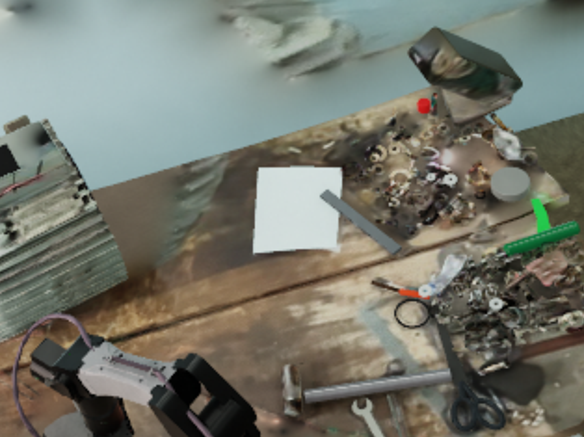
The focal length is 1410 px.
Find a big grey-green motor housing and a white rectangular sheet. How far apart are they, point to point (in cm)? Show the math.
Big grey-green motor housing: at (2, 207), depth ≈ 225.7 cm
White rectangular sheet: at (298, 222), depth ≈ 247.7 cm
Difference across the image ≈ 50.8 cm
Depth difference = 247.7 - 225.7 = 22.0 cm
Total distance = √(difference across the image² + depth difference²) = √(50.8² + 22.0²) = 55.4 cm
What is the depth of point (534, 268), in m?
2.273
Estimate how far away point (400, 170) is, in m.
2.500
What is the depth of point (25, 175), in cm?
225.7
